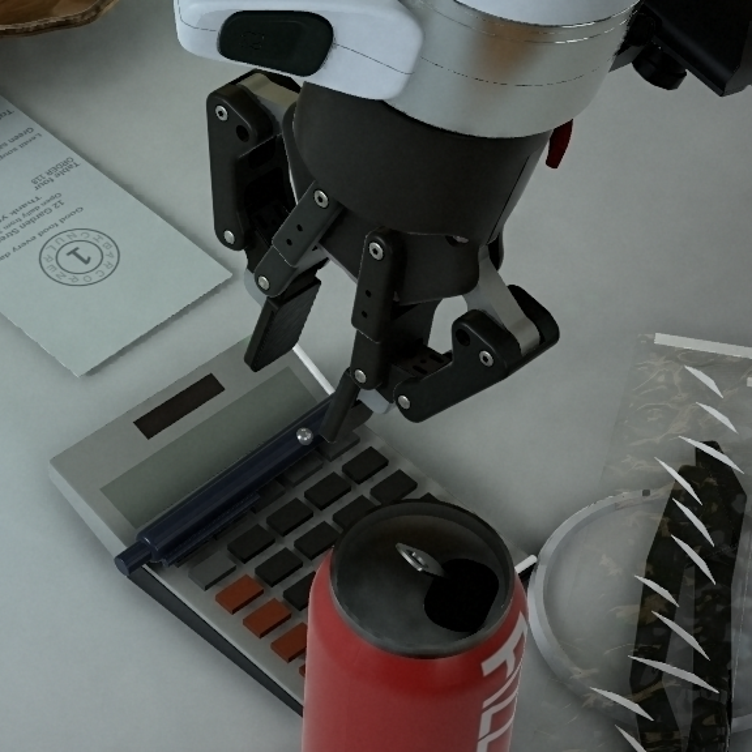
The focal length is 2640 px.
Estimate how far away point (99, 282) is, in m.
1.028
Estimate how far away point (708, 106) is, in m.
1.091
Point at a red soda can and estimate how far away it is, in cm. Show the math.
Pixel: (447, 665)
Endpoints: (308, 622), (527, 633)
Span in the image = sqrt((527 - 308)^2 + (633 - 622)^2) = 219 px
True span: about 6.5 cm
Distance from the camera = focal length * true span / span in the image = 2640 * 6.5 / 219 = 78.4 cm
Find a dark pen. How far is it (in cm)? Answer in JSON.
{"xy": [165, 542], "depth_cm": 91.1}
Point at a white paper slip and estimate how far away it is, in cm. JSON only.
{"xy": [29, 235], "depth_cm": 104.7}
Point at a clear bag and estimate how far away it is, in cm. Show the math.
Pixel: (683, 632)
Endpoints: (583, 541), (749, 561)
Span in the image = sqrt((749 - 583)^2 + (561 - 541)^2) = 167 px
True span: about 5.7 cm
Distance from the camera = focal length * true span / span in the image = 2640 * 5.7 / 167 = 90.1 cm
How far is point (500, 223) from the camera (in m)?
0.803
